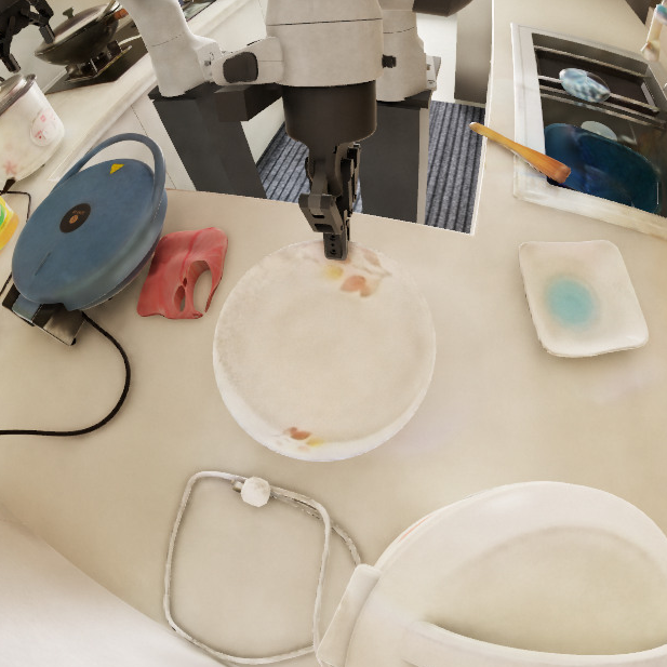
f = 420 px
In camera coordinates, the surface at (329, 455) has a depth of 14 inches.
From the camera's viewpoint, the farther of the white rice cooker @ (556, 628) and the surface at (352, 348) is the surface at (352, 348).
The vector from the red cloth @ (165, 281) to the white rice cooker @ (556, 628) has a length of 22 inches.
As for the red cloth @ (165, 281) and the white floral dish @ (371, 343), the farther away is the red cloth.
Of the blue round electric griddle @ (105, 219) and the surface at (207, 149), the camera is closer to the blue round electric griddle @ (105, 219).
